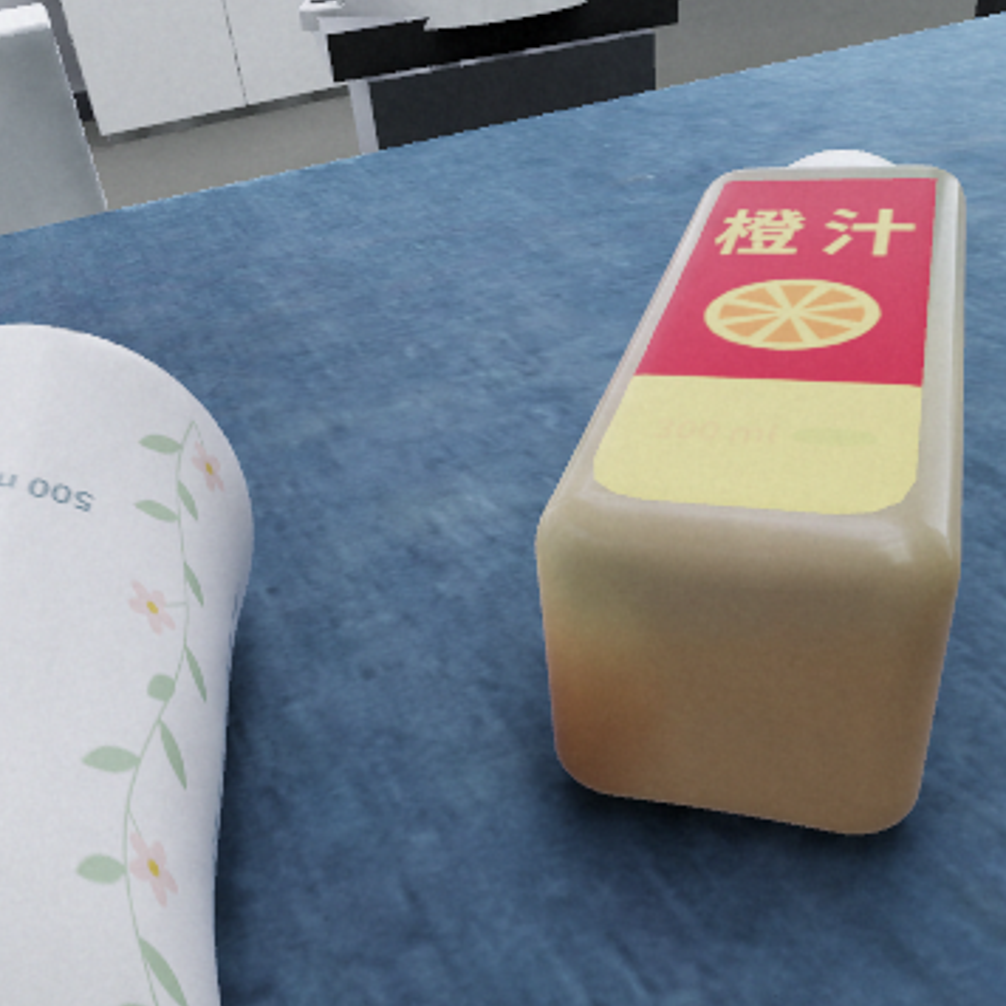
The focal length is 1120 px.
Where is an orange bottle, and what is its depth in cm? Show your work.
Position in the image: (750, 560)
Endpoints: (553, 490), (960, 502)
Apparent size = √((960 - 553)² + (502 - 490)²) = 407 px
Physical size ≈ 4.5 cm
Distance = focal length × physical size / apparent size = 1120 × 4.5 / 407 = 12.4 cm
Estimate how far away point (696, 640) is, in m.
0.130
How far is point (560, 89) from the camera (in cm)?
54.5
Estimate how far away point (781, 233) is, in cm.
18.5
